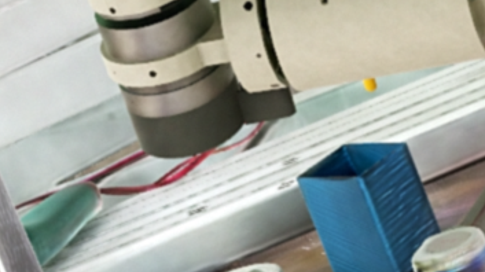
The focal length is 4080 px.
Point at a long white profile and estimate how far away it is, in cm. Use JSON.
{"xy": [235, 158], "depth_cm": 341.1}
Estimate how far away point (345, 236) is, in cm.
312.9
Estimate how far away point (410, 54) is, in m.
2.665
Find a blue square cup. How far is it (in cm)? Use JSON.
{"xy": [360, 224], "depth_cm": 310.9}
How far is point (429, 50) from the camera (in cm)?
266.0
